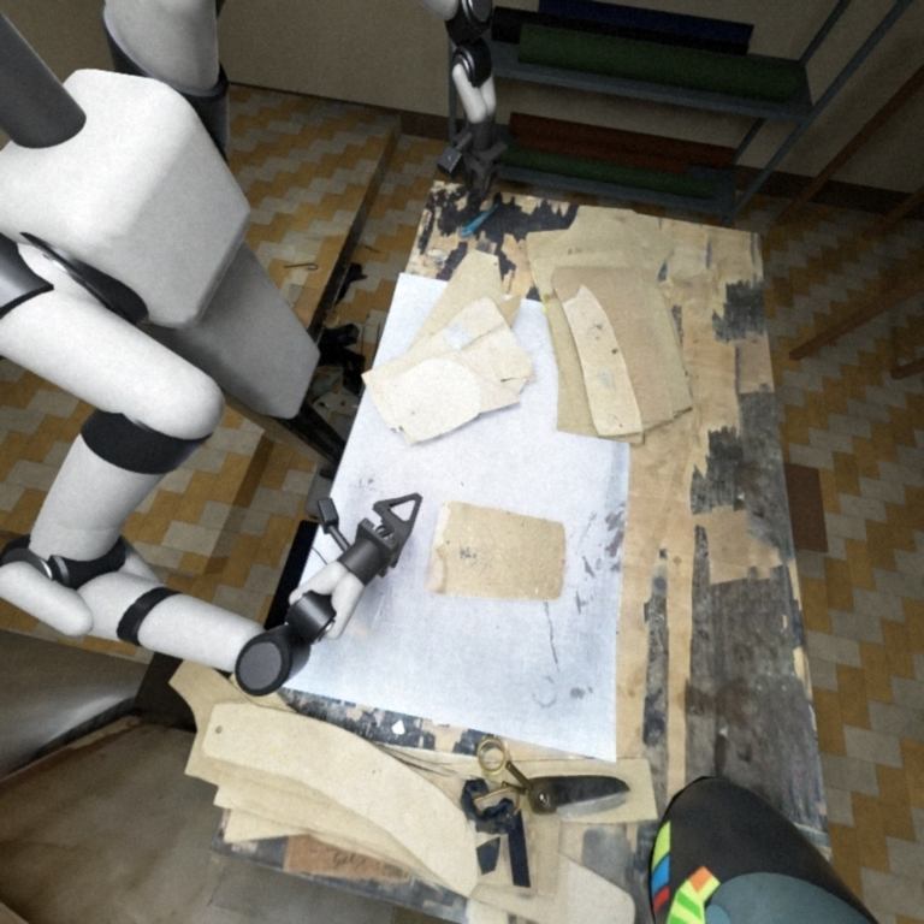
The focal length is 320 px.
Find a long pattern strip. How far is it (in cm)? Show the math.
Location: (431, 811)
Edges: (214, 708), (476, 850)
Apparent span = sqrt((476 - 214)^2 + (850 - 708)^2) = 298 px
True span: about 45.5 cm
Depth = focal length * true span / apparent span = 320 * 45.5 / 298 = 48.9 cm
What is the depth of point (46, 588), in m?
0.345
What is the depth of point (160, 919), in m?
0.548
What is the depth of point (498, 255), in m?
0.802
